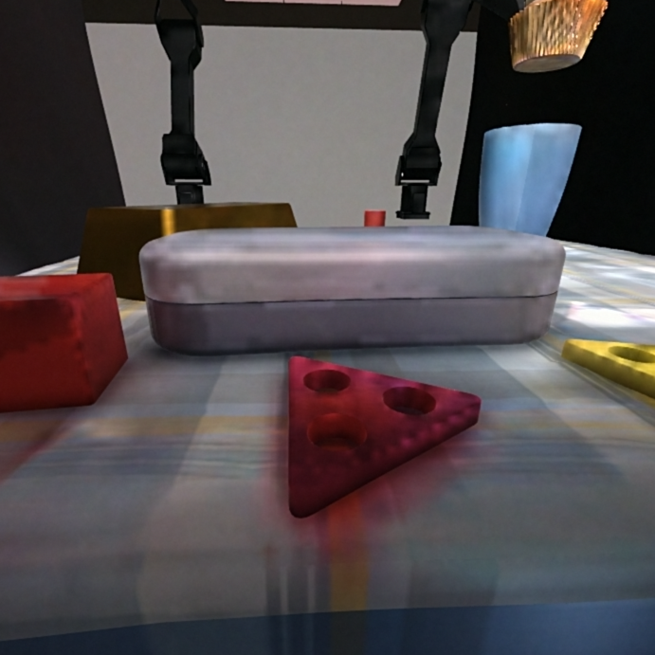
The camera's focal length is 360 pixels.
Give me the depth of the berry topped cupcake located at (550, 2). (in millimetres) 281
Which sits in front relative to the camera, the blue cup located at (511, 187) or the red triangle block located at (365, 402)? red triangle block
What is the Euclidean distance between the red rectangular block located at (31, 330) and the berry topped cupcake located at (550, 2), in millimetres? 398
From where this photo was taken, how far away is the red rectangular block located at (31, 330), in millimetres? 84
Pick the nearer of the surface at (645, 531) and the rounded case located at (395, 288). surface at (645, 531)
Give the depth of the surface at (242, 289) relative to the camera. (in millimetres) 115
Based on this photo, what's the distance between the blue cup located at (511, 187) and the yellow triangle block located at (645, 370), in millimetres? 269
